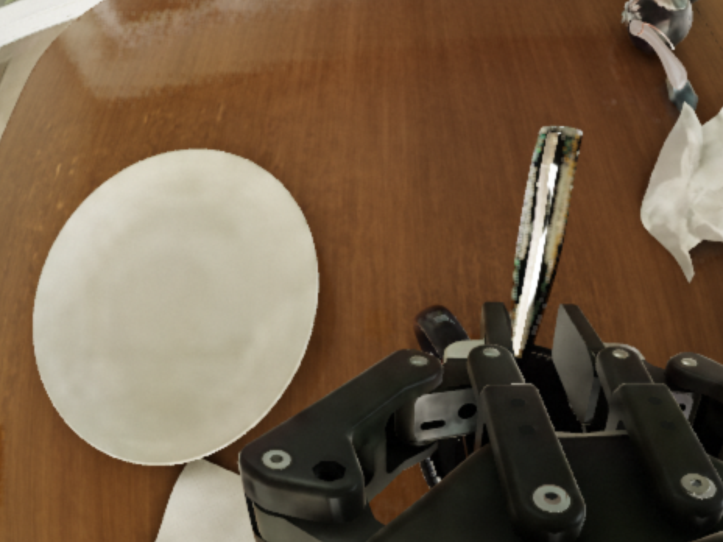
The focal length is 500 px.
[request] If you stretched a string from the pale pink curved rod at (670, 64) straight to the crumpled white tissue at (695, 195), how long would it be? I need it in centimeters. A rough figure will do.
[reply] 13 cm
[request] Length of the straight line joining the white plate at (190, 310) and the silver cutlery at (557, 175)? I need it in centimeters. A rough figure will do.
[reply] 25 cm
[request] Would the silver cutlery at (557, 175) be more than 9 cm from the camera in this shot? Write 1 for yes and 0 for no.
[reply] 1
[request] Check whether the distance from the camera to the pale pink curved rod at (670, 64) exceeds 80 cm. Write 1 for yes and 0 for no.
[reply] 0
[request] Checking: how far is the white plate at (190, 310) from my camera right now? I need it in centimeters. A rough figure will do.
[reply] 32 cm
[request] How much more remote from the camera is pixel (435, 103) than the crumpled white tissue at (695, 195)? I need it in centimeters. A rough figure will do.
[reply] 9 cm
